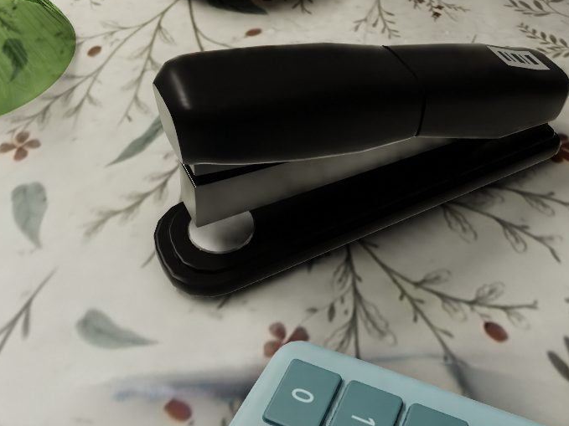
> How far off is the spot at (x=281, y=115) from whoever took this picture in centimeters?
15.6
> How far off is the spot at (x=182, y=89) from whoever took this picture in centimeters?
15.1
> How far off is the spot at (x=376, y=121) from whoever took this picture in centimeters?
17.4
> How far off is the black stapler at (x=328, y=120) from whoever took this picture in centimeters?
16.4
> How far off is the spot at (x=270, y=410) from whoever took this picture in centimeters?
15.5
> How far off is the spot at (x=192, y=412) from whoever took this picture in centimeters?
17.2
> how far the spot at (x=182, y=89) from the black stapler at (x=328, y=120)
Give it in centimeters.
4.0
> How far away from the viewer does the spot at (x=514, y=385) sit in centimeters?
17.4
